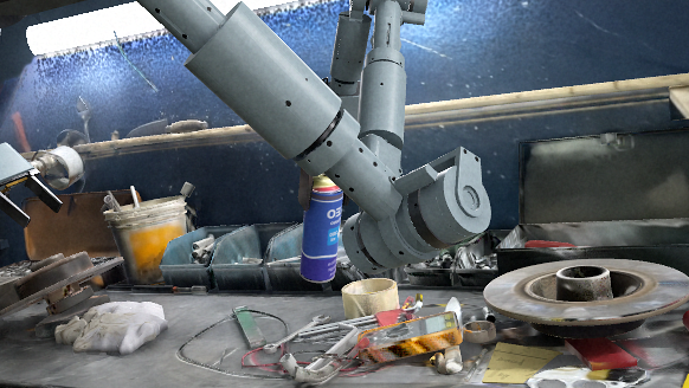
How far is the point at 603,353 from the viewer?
0.882 meters

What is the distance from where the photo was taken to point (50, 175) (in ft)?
5.789

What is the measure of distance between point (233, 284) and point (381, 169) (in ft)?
2.733

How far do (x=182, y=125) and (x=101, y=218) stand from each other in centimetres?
36.1

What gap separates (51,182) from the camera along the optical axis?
5.762 feet

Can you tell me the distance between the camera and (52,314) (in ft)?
4.382

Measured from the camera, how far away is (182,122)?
1.634 metres

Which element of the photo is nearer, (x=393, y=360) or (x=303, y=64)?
(x=303, y=64)

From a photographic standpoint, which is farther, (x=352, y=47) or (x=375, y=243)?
(x=352, y=47)

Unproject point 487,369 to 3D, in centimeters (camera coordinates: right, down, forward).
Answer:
(17.9, 22.0, 90.0)

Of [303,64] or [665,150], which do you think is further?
[665,150]

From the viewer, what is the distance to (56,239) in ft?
6.116

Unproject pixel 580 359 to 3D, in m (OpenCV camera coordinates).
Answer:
(0.290, 0.203, 0.887)

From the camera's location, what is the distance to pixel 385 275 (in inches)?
50.51

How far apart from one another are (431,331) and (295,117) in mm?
451

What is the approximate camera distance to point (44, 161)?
1.681 meters

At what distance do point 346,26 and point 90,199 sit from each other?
43.62 inches

